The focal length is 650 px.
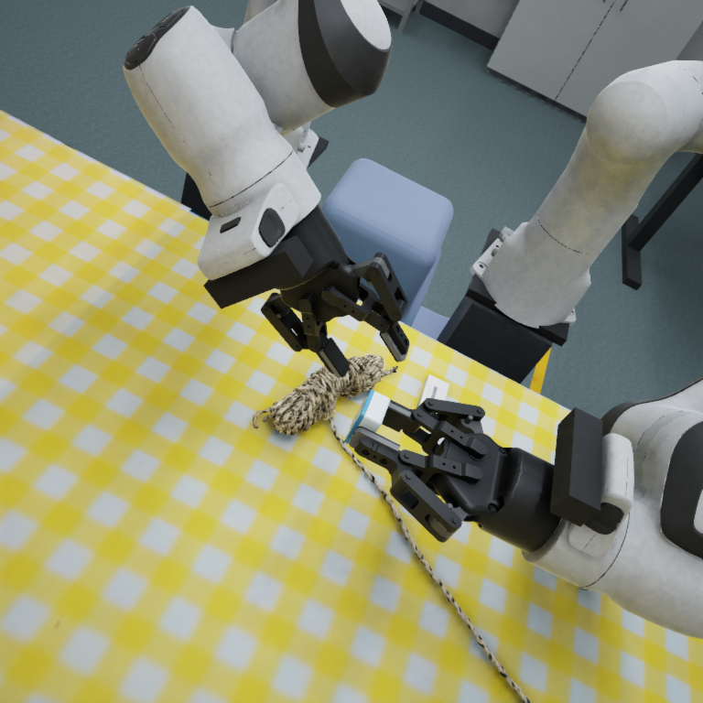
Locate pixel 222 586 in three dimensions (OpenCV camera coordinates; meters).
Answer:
(-0.117, 0.213, 0.588)

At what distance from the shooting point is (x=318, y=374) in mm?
745

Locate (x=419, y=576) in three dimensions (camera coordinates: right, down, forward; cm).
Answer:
(7.0, 23.0, 66.2)

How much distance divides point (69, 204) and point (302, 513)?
510mm

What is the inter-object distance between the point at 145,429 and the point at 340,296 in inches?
10.05

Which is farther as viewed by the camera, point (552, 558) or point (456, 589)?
point (456, 589)

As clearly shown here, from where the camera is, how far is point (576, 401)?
212.3 centimetres

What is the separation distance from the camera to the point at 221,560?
60.3 cm

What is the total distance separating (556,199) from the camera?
0.900 metres

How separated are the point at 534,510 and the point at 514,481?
2.6cm

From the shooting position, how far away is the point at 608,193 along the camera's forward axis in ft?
2.748

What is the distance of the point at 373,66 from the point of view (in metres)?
0.520

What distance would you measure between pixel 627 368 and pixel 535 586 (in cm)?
183.8

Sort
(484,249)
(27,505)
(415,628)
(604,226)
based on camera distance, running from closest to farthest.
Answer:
(27,505), (415,628), (604,226), (484,249)

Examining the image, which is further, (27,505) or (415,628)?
(415,628)

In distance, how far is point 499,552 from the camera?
715 millimetres

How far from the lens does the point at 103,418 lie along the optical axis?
65.8 cm
